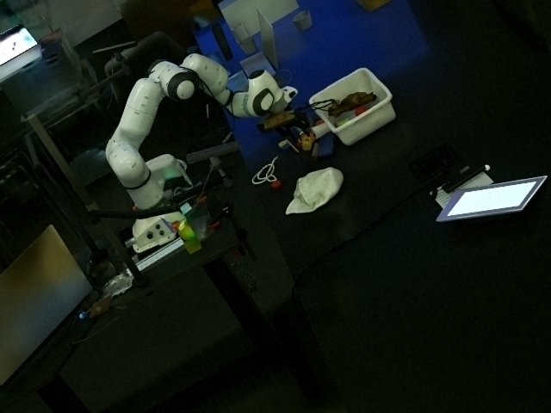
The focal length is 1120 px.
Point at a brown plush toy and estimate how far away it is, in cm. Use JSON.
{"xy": [364, 99], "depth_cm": 439.9}
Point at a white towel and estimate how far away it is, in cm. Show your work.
Position in the image: (306, 196)
Edges: (291, 202), (343, 176)
Size in the image = sqrt((343 - 291)^2 + (202 - 176)^2) = 58 px
Physical size: about 21.7 cm
Distance = focal length * physical size / size in the image = 1120 * 21.7 / 58 = 419.0 cm
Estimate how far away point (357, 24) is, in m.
5.121
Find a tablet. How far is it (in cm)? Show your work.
Position in the image: (500, 199)
Edges: (444, 207), (536, 193)
Size in the image = sqrt((536 - 444)^2 + (207 - 193)^2) = 93 px
Physical size: about 30.5 cm
Distance = focal length * physical size / size in the image = 1120 * 30.5 / 93 = 367.3 cm
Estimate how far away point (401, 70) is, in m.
4.574
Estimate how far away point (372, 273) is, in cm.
359.7
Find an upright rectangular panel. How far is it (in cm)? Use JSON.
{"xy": [269, 48], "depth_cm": 520.8}
